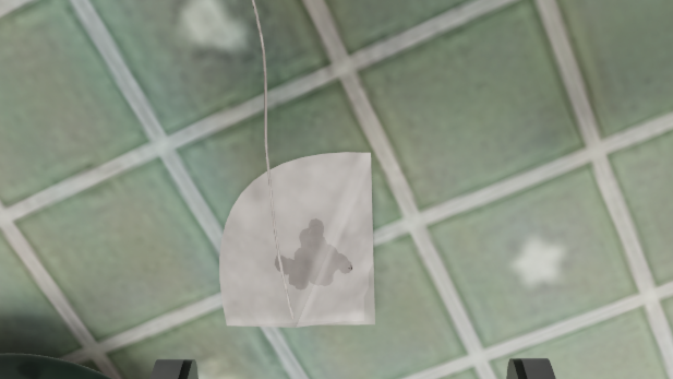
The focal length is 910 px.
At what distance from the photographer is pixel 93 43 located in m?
0.218

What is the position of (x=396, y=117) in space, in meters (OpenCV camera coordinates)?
(0.015, -0.018, 0.225)

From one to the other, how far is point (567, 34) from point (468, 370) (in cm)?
10.0

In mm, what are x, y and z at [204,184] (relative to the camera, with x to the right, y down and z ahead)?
(-34, -1, 234)

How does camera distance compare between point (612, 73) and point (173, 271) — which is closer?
point (612, 73)

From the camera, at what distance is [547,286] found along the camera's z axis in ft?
0.808

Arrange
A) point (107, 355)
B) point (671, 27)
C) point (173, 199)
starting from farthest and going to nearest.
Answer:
point (107, 355) > point (173, 199) > point (671, 27)

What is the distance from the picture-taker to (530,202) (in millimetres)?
235

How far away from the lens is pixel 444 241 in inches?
9.47

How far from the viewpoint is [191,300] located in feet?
0.819

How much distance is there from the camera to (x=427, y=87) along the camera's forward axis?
0.728 ft

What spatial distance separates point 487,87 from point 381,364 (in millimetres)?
86

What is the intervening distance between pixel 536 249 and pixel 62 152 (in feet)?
0.412

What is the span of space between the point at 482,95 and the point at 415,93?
0.017m

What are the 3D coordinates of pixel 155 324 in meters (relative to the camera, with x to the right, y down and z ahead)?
(-0.050, 0.038, 0.253)

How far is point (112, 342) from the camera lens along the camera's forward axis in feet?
0.839

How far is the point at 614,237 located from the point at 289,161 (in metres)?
0.088

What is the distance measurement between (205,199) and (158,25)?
0.046 metres

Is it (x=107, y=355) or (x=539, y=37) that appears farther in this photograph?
(x=107, y=355)

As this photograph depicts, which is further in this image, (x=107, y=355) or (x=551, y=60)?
(x=107, y=355)

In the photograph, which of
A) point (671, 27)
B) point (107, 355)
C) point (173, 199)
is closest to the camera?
point (671, 27)

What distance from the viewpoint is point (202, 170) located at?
23.2 cm

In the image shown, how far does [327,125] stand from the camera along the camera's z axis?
0.227 metres
